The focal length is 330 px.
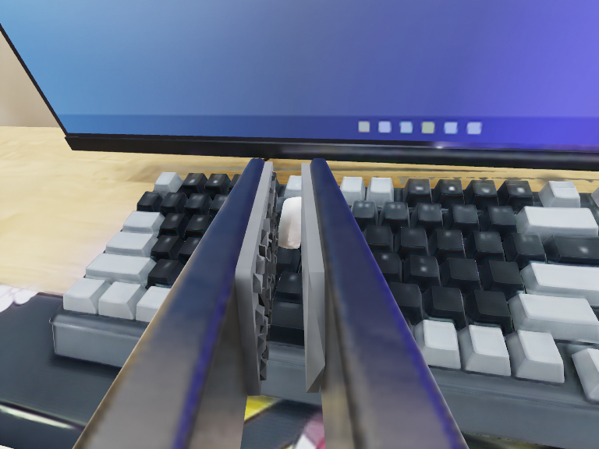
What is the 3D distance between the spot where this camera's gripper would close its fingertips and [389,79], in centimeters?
13.1

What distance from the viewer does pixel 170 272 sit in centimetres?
18.5

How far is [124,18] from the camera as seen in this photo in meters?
0.20

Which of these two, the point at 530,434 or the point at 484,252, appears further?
the point at 484,252

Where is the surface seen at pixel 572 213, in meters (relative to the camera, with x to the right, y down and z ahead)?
(0.150, -0.006, 0.179)

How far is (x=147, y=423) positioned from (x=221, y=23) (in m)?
0.21

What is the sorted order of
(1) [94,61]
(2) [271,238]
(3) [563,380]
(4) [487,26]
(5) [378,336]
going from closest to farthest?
(5) [378,336] → (2) [271,238] → (3) [563,380] → (4) [487,26] → (1) [94,61]

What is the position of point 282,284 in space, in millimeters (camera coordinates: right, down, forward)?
(-9, 31, 170)

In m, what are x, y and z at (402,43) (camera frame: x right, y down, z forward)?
(0.054, -0.095, 0.171)

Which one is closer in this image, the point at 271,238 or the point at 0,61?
the point at 271,238

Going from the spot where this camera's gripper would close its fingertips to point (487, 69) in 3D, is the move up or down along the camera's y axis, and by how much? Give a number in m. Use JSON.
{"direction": "up", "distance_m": 0.075}

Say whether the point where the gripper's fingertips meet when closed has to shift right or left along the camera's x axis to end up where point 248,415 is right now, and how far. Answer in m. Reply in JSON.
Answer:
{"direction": "left", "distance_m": 0.021}

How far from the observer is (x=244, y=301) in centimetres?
4.3

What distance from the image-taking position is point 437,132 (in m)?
0.19

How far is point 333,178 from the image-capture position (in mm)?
71

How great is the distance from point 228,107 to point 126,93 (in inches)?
3.07

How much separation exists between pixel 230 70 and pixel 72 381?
0.653 ft

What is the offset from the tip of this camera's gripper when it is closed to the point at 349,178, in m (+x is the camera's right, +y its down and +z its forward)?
(0.037, -0.026, 0.134)

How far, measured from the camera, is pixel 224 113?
0.724 ft

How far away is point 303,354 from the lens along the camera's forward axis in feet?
0.50

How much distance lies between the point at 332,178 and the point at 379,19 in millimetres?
140

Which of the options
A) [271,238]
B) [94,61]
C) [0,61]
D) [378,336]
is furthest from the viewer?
[0,61]

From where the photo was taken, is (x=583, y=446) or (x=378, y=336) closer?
(x=378, y=336)

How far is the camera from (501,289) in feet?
0.52

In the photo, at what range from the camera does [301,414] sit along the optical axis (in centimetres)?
15.2

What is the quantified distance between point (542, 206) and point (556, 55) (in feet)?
0.28

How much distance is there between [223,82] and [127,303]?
0.473ft
